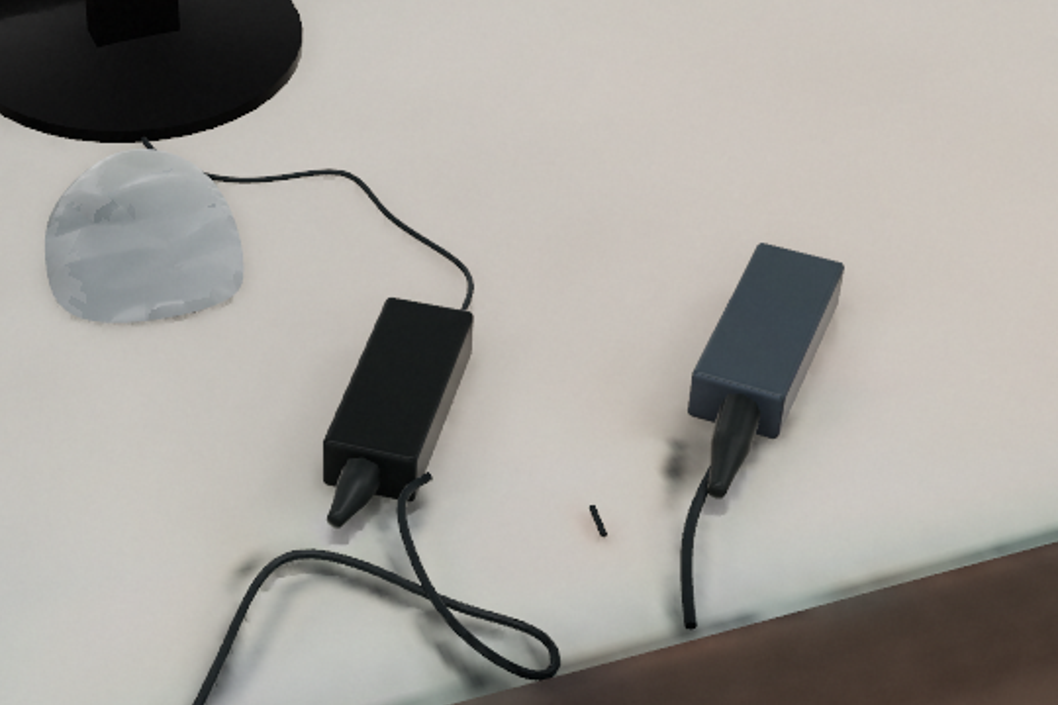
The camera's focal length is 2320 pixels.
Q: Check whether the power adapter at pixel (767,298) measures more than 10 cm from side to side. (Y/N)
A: N
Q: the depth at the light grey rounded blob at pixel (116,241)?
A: About 120.0 cm
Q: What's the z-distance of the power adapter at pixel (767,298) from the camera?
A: About 111.8 cm
